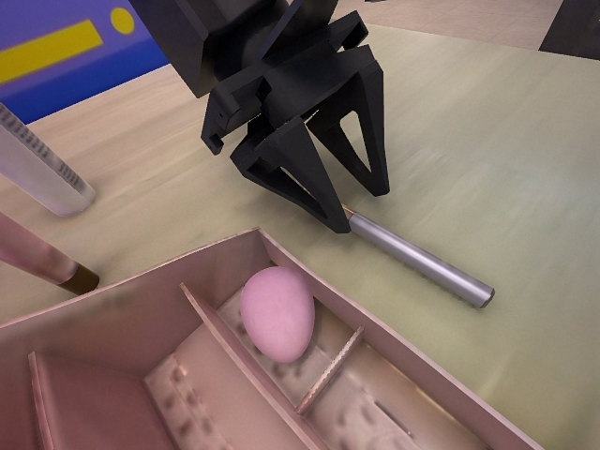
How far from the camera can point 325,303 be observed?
156 millimetres

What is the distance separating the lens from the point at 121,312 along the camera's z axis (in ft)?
0.387

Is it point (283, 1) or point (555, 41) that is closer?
point (283, 1)

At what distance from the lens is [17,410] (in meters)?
0.105

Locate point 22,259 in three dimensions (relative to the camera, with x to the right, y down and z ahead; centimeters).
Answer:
(-16.3, 2.0, 15.4)

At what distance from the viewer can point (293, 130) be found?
0.123 m

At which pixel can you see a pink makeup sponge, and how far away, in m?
[286,307], 0.128 m

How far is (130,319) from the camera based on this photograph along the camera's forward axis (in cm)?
12.4

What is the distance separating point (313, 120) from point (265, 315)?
5.49 inches

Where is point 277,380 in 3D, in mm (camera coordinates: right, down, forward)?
(-12, 83, 141)

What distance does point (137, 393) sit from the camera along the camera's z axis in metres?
0.134

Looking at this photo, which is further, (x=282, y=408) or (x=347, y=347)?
(x=347, y=347)

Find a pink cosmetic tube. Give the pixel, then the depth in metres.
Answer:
(56,264), 0.170 metres

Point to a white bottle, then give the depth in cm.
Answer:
[31, 166], 21.3 cm

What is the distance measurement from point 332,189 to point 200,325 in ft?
0.387

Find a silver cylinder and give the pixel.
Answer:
(465,284)

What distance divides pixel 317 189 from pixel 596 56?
3.771 feet

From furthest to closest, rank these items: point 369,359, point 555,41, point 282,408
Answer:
1. point 555,41
2. point 369,359
3. point 282,408

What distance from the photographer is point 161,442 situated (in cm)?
12.0

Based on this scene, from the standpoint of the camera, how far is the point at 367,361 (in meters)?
0.140

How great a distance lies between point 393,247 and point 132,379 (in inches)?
6.60
